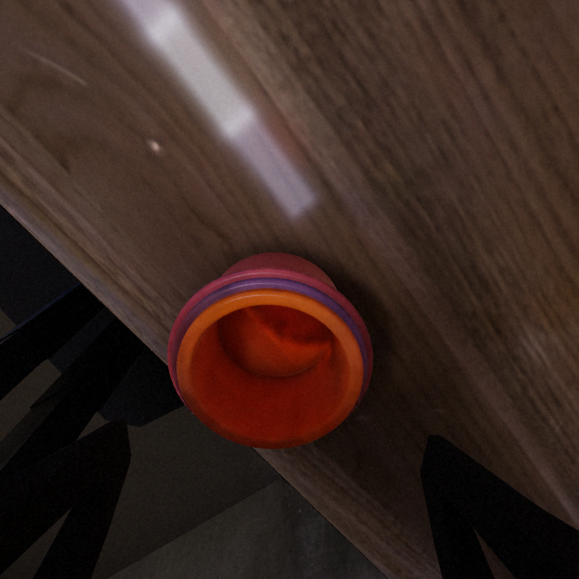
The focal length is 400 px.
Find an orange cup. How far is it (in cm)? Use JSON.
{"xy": [302, 383], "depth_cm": 15.8}
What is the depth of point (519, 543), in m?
0.06
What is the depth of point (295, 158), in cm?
14.8
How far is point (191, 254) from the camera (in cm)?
16.3
